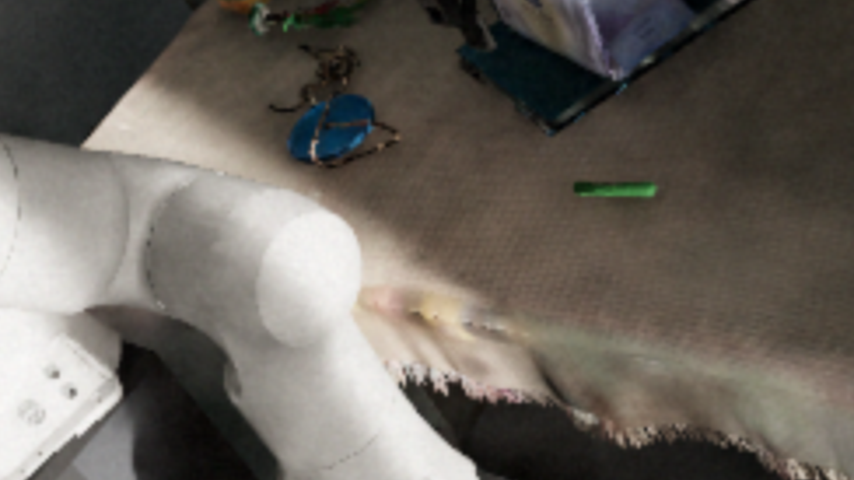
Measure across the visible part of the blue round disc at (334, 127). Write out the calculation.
Physical size ~ 10.5 cm
Endpoints: (291, 150), (374, 108)
Size in the image = sqrt((374 - 291)**2 + (150 - 108)**2) = 93 px
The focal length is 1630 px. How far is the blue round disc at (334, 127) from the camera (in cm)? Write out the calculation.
Distance = focal length * physical size / size in the image = 1630 * 10.5 / 93 = 184.0 cm
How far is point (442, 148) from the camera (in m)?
1.739
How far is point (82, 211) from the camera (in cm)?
101.5
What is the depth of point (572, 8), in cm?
163.1
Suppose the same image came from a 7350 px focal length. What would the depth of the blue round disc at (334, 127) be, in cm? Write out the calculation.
Distance = focal length * physical size / size in the image = 7350 * 10.5 / 93 = 829.8 cm
